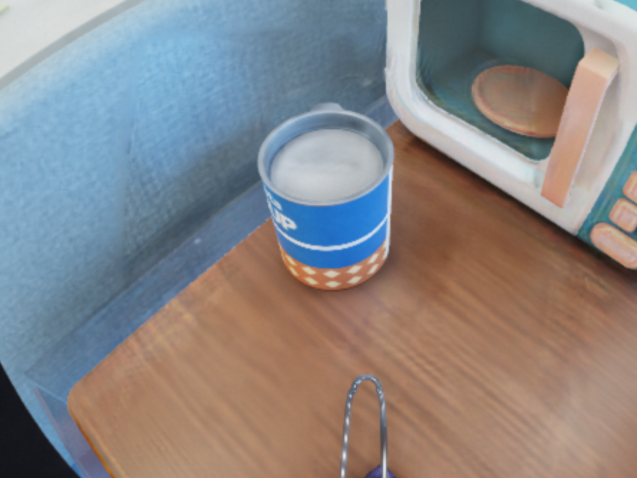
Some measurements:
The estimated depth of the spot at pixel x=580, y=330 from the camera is 0.242 meters.
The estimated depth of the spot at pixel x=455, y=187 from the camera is 0.310 meters.
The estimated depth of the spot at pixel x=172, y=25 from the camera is 0.286 meters.
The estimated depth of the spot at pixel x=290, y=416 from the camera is 0.233 meters.
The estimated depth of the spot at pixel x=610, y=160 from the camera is 0.219 meters.
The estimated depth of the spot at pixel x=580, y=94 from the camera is 0.194 meters.
